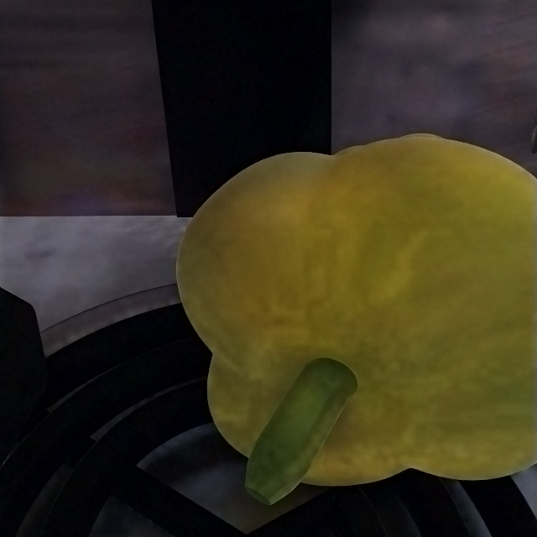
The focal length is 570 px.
Please report the distance between the fingertips and the surface at x=253, y=518.
[1] 40 millimeters [2] 68 millimeters
[1]
Please report the distance between the fingertips and the surface at x=23, y=524.
[1] 29 millimeters [2] 63 millimeters
[2]
Please report the distance between the fingertips and the surface at x=185, y=458.
[1] 86 millimeters [2] 162 millimeters [3] 46 millimeters [4] 303 millimeters
[3]
